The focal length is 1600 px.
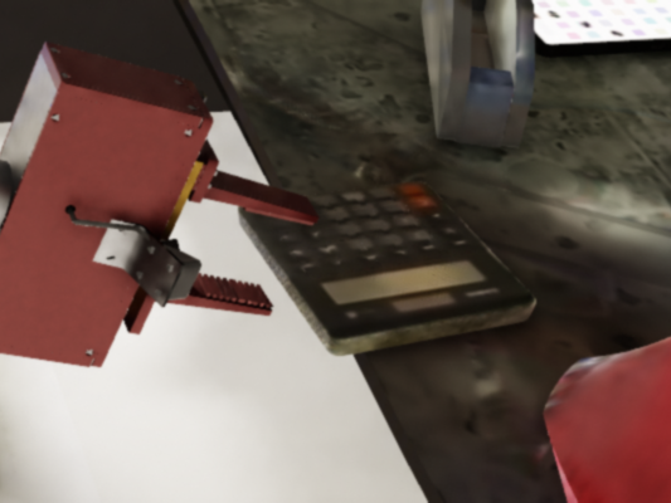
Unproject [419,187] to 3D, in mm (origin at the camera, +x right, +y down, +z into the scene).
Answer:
(52, -39, 982)

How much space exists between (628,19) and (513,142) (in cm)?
23.1

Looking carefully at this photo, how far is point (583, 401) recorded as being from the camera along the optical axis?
76.9 cm

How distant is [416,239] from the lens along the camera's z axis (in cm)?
93.0

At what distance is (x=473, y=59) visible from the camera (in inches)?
43.86

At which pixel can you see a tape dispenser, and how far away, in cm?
[465,74], 102.9 cm

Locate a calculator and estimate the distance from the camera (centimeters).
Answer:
[348, 272], 89.5 centimeters

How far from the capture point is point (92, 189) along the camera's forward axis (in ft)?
2.634

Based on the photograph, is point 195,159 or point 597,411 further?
point 195,159

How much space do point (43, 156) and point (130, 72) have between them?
2.55 inches

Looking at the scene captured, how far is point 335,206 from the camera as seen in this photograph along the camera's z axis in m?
0.948

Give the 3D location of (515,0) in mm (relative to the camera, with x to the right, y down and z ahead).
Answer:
(120, -167, 1064)

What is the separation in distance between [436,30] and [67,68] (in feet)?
1.306

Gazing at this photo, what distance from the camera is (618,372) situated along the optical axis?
770mm

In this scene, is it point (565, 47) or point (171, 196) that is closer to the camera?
point (171, 196)

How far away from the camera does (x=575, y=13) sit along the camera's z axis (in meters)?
1.224

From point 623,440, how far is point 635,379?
0.035 metres

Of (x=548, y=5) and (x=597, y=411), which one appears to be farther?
(x=548, y=5)

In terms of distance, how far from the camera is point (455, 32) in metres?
1.041
